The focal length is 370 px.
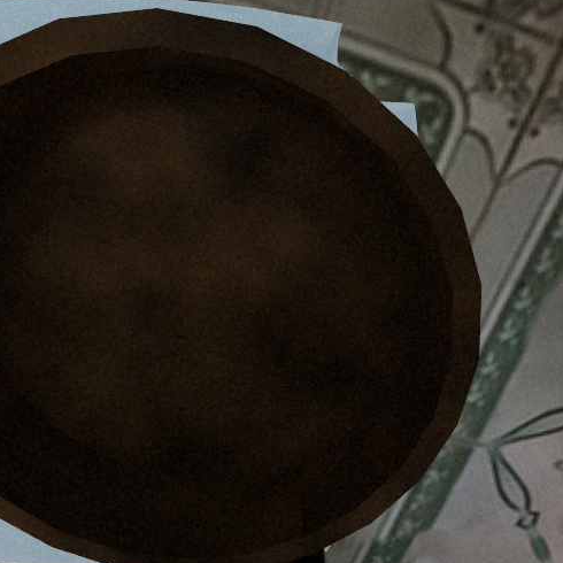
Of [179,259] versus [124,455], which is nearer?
[179,259]

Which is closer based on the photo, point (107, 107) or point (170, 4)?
point (107, 107)

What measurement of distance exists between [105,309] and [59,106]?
0.145 ft

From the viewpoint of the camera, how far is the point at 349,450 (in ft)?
0.310

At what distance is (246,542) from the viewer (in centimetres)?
9.0

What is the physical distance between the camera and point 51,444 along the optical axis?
0.317ft

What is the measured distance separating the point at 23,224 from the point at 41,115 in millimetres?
24

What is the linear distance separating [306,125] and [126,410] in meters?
0.080

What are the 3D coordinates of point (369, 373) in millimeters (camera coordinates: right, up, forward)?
(21, -21, 92)

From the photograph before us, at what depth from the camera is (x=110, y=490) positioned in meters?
0.098

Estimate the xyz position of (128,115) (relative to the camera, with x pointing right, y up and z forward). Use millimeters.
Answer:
(-30, 33, 70)

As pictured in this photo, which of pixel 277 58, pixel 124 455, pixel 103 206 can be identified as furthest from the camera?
pixel 124 455

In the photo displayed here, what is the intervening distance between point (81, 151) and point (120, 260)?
0.079ft

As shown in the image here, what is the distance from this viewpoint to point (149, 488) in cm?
10.2

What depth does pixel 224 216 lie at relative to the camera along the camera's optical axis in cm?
7.8

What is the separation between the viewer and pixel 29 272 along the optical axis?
84 mm

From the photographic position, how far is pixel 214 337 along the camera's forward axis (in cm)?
8.9
